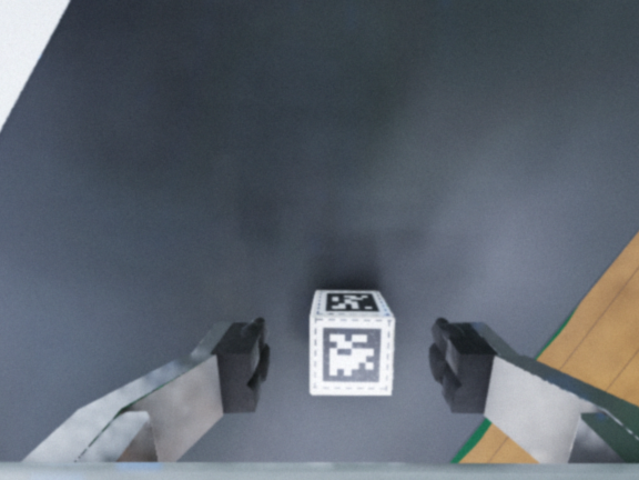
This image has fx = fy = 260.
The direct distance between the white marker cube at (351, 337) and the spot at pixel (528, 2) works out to 14.9 cm.
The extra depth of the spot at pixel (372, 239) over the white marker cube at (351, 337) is 2.6 cm.
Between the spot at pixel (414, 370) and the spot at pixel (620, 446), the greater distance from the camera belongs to the spot at pixel (414, 370).
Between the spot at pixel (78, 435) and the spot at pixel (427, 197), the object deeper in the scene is the spot at pixel (427, 197).
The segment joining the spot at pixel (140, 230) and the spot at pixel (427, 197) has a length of 12.9 cm.
